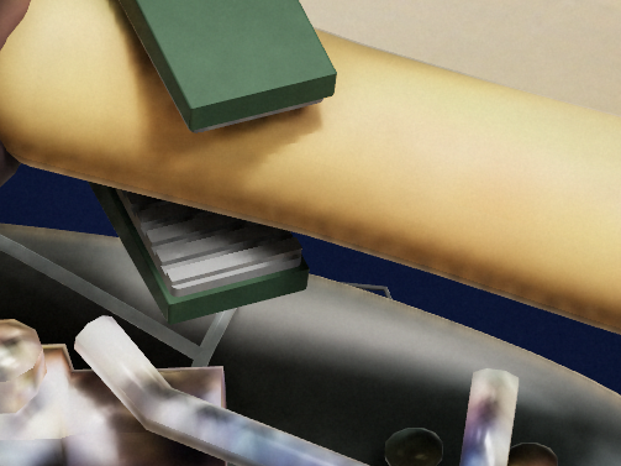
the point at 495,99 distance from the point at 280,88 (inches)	1.4
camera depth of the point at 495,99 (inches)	29.8
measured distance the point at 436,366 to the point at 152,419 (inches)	3.2
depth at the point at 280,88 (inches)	29.1
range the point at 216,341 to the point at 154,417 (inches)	2.7
